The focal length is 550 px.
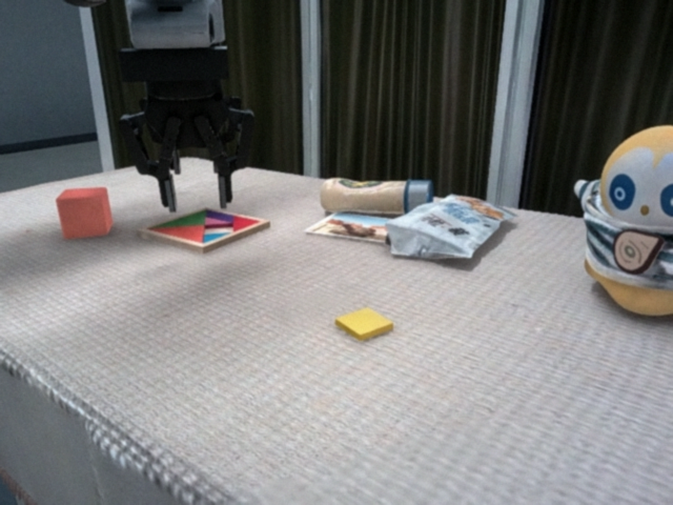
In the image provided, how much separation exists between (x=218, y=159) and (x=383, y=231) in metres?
0.231

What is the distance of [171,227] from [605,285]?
503mm

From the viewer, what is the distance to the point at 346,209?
76.8 centimetres

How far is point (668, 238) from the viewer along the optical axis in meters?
0.449

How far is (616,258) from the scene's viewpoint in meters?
0.469

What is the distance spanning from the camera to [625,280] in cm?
46.8

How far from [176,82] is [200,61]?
0.053 metres

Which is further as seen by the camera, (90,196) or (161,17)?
(90,196)

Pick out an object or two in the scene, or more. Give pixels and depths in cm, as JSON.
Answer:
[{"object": "mayonnaise bottle", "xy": [332, 198], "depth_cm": 77.0}, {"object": "tangram puzzle tray", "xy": [233, 236], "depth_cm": 68.1}, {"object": "snack bag", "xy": [452, 228], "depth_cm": 63.2}, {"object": "red cube", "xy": [85, 211], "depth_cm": 69.9}, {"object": "yellow square block", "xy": [362, 326], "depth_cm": 46.1}, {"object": "large red triangle", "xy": [198, 234], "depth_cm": 68.6}]

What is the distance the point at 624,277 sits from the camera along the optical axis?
0.469 metres

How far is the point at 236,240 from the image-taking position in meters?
0.686

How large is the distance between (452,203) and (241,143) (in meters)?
0.275

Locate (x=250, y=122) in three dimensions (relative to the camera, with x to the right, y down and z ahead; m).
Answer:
(-0.089, -0.134, 0.573)

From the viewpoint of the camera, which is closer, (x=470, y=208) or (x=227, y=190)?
(x=227, y=190)

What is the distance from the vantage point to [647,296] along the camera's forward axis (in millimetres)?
464

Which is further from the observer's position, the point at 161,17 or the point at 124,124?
the point at 124,124

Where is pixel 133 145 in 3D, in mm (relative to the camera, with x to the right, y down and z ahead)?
(-206, -108, 561)

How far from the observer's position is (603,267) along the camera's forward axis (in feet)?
1.608
